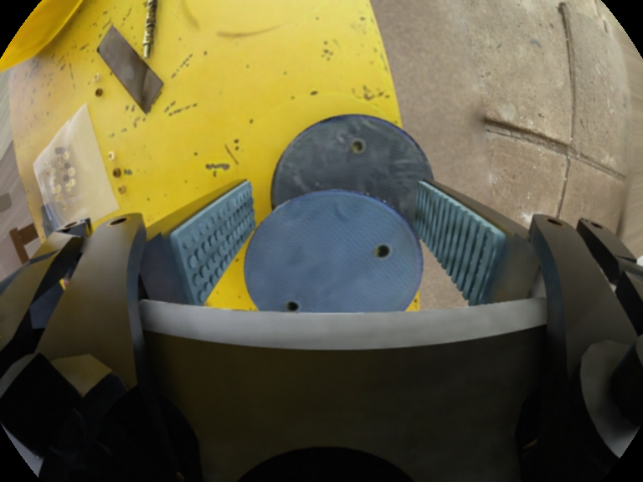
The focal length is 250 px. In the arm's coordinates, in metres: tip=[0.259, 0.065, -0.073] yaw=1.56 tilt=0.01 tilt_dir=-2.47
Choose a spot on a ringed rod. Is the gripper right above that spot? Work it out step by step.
Ringed rod: pixel (150, 41)
Where the gripper would land: (334, 192)
Error right in the image: about -0.102 m
Error up in the image: about 0.098 m
Image right, in the arm's axes = (cos(yaw), sin(yaw)) = (cos(1.56), sin(1.56)) = (0.011, 1.000)
Image up, in the arm's axes = (-sin(yaw), cos(yaw)) = (-1.000, 0.011)
Move = error right * image right + error up * image up = -0.102 * (0.011, 1.000) + 0.098 * (-1.000, 0.011) = (-0.099, -0.101) m
Target = tip + move = (0.259, 0.065) + (-0.099, -0.101) = (0.160, -0.036) m
Length of the move = sqrt((-0.099)^2 + (-0.101)^2) = 0.141 m
Lined up (within 0.02 m)? 0.141 >= 0.02, so no
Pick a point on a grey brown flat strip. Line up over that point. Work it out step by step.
Grey brown flat strip: pixel (128, 58)
Where the gripper would land: (334, 192)
Error right in the image: about -0.123 m
Error up in the image: about 0.095 m
Image right, in the arm's axes = (cos(yaw), sin(yaw)) = (cos(1.56), sin(1.56)) = (0.011, 1.000)
Image up, in the arm's axes = (-sin(yaw), cos(yaw)) = (-1.000, 0.011)
Move = error right * image right + error up * image up = -0.123 * (0.011, 1.000) + 0.095 * (-1.000, 0.011) = (-0.096, -0.122) m
Target = tip + move = (0.259, 0.065) + (-0.096, -0.122) = (0.163, -0.057) m
Length of the move = sqrt((-0.096)^2 + (-0.122)^2) = 0.155 m
Lined up before the move (within 0.02 m)? 0.155 >= 0.02, so no
